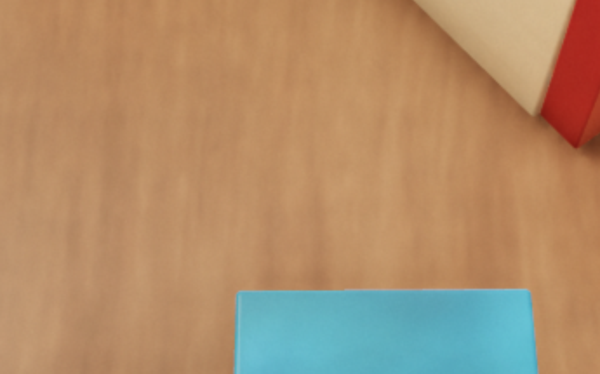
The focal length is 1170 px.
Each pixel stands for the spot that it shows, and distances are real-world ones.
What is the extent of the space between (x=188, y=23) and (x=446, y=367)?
10.8 cm

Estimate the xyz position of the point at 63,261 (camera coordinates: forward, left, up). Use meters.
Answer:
(0.182, 0.037, -0.012)

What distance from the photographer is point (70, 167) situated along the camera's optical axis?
0.190 meters

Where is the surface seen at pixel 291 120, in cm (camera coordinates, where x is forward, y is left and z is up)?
(19.4, 0.1, 1.1)

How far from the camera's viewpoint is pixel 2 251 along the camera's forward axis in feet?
0.601

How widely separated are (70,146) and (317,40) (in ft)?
0.149

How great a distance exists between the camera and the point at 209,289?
180 millimetres

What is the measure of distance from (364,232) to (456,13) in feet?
0.132

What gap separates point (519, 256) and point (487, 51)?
35 millimetres

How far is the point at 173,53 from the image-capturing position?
0.200 m

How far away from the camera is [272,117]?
194 millimetres

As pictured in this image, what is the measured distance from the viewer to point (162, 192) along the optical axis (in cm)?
18.8

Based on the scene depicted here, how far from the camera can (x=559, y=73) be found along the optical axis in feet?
0.593

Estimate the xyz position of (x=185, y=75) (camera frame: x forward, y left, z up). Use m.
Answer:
(0.198, 0.019, 0.019)

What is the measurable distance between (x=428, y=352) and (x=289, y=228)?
7.4 cm

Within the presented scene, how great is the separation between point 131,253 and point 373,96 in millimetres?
48

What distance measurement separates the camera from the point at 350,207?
0.186 m

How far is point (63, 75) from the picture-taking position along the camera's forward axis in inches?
7.81
